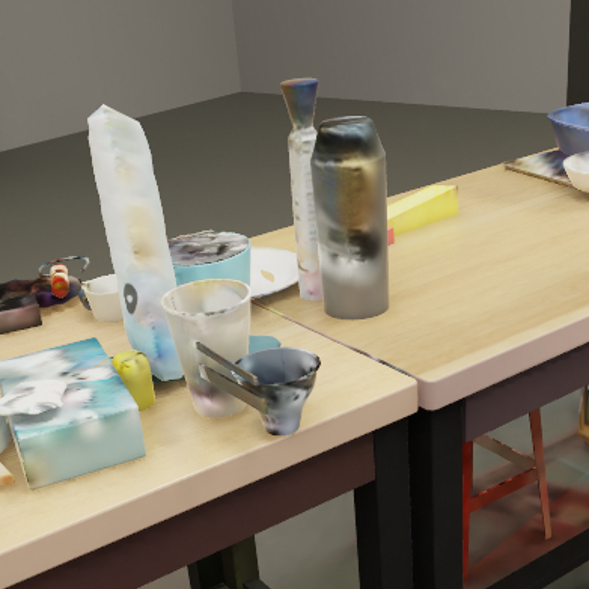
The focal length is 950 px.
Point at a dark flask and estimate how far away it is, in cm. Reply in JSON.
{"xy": [347, 237], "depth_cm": 116.7}
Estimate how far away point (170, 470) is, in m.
0.93
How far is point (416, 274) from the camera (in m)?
1.34
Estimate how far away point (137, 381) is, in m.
1.04
